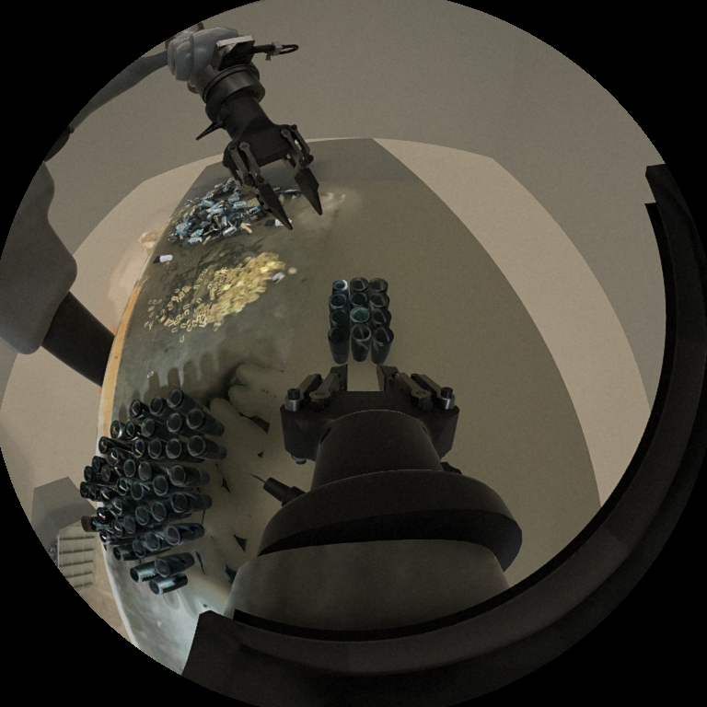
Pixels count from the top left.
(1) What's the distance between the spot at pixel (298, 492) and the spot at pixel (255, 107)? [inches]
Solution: Approximately 13in
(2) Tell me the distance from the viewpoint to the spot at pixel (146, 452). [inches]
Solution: Approximately 8in
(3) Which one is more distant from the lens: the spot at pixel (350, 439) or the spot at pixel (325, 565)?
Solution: The spot at pixel (350, 439)
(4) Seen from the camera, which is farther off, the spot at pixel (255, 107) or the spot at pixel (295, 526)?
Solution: The spot at pixel (255, 107)
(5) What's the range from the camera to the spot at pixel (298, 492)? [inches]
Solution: Approximately 3in
